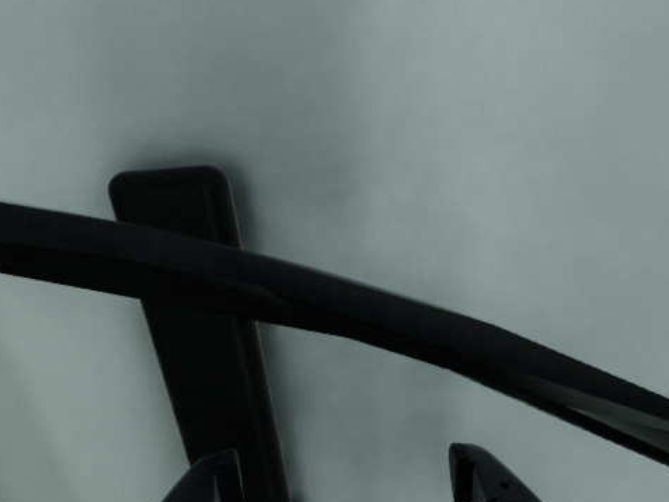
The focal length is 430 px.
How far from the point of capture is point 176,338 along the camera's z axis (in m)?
0.091

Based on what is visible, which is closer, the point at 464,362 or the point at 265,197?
the point at 464,362

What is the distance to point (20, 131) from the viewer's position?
0.300 ft

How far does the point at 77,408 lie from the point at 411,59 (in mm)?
111

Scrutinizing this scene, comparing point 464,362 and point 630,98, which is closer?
point 464,362

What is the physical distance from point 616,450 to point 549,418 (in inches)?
0.92

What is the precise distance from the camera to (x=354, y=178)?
8.9 cm

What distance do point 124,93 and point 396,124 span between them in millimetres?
51

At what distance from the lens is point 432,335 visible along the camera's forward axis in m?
0.032

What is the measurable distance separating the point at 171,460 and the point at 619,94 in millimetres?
134

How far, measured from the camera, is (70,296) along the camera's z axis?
101mm

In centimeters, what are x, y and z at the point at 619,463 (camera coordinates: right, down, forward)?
(8.0, 5.9, 10.4)

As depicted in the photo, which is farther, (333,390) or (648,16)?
(333,390)

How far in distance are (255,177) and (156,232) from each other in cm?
5.8

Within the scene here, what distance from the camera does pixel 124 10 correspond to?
0.084 metres

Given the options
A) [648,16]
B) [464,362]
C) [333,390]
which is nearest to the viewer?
[464,362]

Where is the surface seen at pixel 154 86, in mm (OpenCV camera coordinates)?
(-32, -30, 87)

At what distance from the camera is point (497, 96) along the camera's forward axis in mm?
82

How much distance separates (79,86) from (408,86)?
0.061 meters

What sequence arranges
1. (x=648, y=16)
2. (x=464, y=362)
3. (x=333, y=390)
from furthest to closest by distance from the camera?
(x=333, y=390) → (x=648, y=16) → (x=464, y=362)

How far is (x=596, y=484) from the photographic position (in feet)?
0.350

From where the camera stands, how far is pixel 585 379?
31 millimetres

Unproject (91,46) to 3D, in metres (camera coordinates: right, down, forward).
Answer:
(-0.042, -0.036, 0.086)
